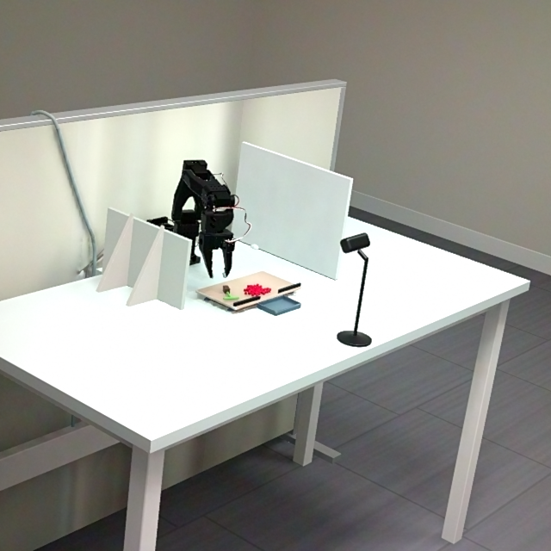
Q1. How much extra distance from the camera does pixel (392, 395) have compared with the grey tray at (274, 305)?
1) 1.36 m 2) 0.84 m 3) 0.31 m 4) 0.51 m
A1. 1) 1.36 m

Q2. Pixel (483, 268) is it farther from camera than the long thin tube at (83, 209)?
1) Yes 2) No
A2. 1) Yes

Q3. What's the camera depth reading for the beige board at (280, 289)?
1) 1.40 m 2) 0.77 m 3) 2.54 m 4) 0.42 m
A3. 3) 2.54 m

